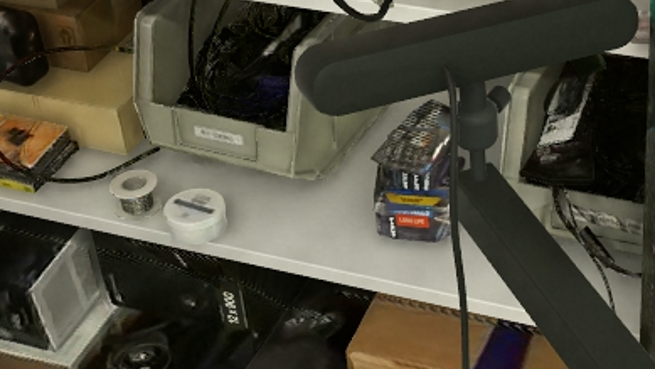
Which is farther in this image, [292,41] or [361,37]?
[292,41]

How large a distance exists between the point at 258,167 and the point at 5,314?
416mm

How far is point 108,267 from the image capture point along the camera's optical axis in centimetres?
178.6

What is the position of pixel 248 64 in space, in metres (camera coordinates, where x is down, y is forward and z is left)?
(-0.135, 1.673, 0.089)

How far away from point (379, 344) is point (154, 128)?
13.58 inches

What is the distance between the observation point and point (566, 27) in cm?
72.7

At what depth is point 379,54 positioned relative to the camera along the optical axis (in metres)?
0.706

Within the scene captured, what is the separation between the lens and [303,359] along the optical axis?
1732mm

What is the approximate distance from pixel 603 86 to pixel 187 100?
47.1 centimetres

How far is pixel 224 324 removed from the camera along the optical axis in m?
1.757

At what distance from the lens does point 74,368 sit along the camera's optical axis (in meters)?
1.795

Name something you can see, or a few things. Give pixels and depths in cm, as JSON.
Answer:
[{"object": "spool", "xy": [140, 192], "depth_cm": 158.3}]

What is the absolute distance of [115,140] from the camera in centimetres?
169.3

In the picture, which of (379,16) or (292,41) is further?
(292,41)

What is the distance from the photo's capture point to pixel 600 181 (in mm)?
1430

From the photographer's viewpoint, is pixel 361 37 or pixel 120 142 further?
pixel 120 142

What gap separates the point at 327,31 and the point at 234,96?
151 millimetres

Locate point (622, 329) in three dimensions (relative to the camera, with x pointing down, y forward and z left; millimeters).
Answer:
(67, 675, -136)
